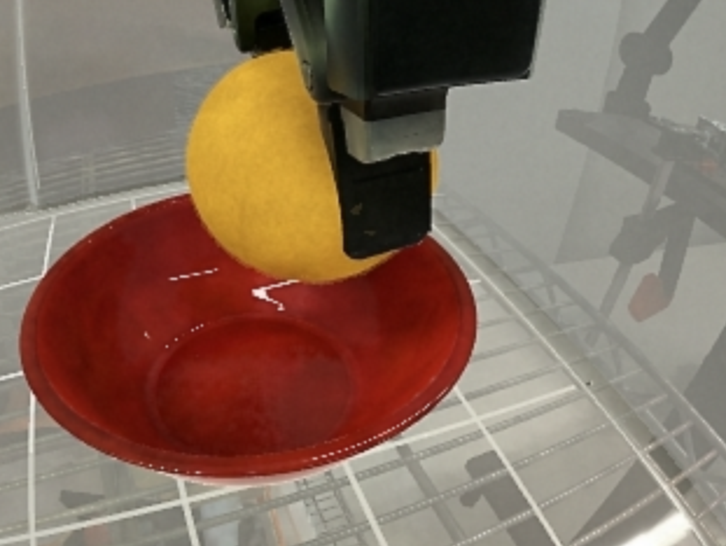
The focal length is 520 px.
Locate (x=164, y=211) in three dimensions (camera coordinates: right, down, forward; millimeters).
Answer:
(-88, -30, 223)

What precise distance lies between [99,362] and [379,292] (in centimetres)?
12.0

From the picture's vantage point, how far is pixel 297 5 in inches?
3.26

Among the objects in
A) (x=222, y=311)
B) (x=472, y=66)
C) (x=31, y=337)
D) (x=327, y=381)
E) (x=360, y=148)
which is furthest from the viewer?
(x=222, y=311)

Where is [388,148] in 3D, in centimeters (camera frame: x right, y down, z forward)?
(0.5, -2.3, 9.3)

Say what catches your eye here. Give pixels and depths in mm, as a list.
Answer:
- yellow ball [255,143]: 104 mm

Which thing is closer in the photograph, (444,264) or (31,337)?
(31,337)

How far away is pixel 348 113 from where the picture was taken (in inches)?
3.70

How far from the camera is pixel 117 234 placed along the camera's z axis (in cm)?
20.7

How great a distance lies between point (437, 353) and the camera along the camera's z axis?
0.176 m

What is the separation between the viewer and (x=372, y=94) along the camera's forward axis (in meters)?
0.072

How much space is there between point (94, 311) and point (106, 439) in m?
0.093

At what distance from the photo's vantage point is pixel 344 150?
0.333 ft

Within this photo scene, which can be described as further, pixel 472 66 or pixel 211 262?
pixel 211 262

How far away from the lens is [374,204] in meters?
0.111

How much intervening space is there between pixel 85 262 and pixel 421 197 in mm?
146

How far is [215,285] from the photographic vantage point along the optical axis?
238 mm

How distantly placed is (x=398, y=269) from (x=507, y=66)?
15.0cm
